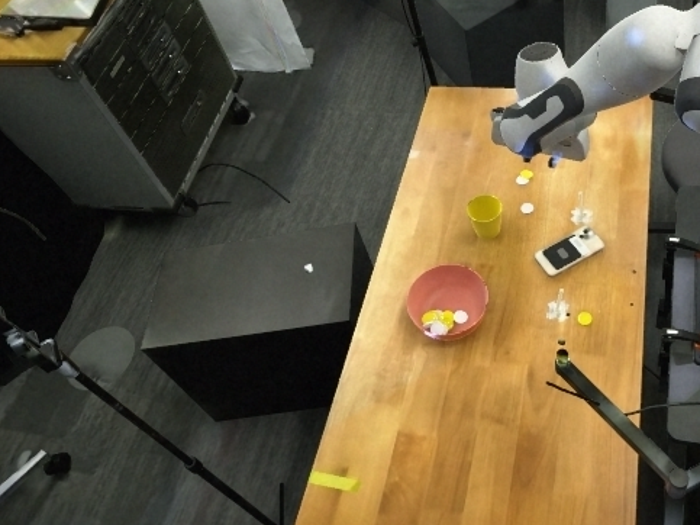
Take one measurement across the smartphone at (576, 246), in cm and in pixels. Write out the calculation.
Physical size ≈ 14.6 cm
Opposite edges: (540, 267), (597, 236)
Size in pixels = √((597 − 540)² + (267 − 236)²) = 65 px
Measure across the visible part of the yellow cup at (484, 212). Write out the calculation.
Physical size ≈ 10.1 cm
Opposite edges: (484, 194), (484, 239)
Size in pixels = 239 − 194 = 45 px
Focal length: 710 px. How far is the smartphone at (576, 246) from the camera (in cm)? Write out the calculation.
Depth = focal length × physical size / size in pixels = 710 × 14.6 / 65 = 159.5 cm
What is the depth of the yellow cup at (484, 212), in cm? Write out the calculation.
Depth = focal length × physical size / size in pixels = 710 × 10.1 / 45 = 159.4 cm
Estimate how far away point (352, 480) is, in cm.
132.3
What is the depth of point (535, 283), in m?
1.52
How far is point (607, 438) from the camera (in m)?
1.30
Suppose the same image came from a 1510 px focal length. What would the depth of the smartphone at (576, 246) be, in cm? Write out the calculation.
Depth = focal length × physical size / size in pixels = 1510 × 14.6 / 65 = 339.2 cm
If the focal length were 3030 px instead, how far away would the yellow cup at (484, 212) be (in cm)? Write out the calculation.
Depth = focal length × physical size / size in pixels = 3030 × 10.1 / 45 = 680.1 cm
